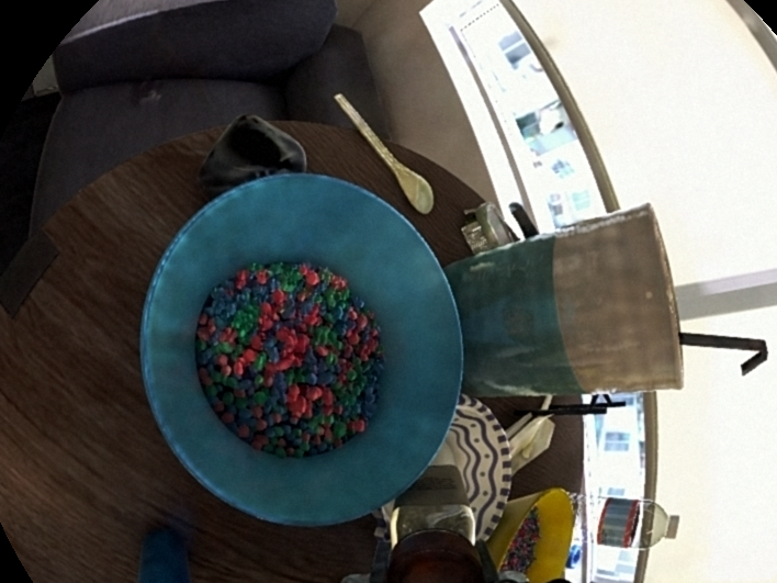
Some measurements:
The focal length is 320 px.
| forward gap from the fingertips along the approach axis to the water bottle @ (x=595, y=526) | 157 millimetres |
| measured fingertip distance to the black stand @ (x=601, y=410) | 220 millimetres |
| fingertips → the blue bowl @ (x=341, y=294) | 167 millimetres |
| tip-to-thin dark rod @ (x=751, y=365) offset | right 289 millimetres, then up 89 millimetres, then forward 29 millimetres |
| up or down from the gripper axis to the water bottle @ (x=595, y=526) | down |
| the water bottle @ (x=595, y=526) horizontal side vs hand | right |
